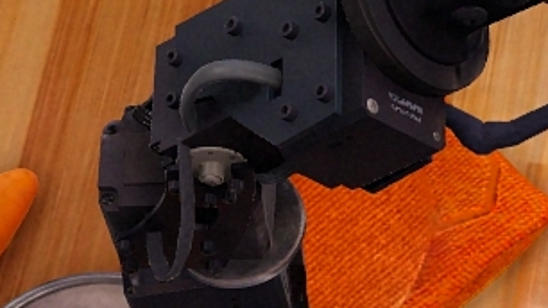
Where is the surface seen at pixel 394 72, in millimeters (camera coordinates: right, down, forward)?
(30, -20, 697)

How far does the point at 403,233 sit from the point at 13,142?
0.492 ft

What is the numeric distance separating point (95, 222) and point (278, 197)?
19.8 centimetres

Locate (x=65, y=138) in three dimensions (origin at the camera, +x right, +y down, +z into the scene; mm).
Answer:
(-76, -6, 1023)

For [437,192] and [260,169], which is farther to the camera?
[437,192]

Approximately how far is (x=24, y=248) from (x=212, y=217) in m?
0.231

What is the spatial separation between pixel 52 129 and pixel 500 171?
16.5cm

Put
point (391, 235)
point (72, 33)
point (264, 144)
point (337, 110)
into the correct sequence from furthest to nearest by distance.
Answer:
point (72, 33) > point (391, 235) > point (264, 144) > point (337, 110)

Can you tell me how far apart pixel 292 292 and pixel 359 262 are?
9.3 centimetres

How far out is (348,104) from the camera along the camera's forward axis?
2.278 feet

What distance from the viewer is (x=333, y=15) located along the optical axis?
70.7 cm

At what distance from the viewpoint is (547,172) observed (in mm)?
992

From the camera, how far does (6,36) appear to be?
3.432 feet

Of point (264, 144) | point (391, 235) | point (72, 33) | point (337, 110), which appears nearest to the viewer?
point (337, 110)

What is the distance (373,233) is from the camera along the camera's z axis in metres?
0.982

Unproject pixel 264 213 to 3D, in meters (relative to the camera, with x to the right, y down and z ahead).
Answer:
(-0.003, 0.017, 0.788)

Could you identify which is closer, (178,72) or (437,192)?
(178,72)

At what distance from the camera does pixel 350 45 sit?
0.702 m

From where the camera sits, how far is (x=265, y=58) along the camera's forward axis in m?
0.722

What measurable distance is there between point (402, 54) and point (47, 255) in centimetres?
33.1

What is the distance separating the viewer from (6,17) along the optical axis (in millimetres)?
1050

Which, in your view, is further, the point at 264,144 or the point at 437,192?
the point at 437,192

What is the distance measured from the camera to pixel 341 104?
69.6 cm
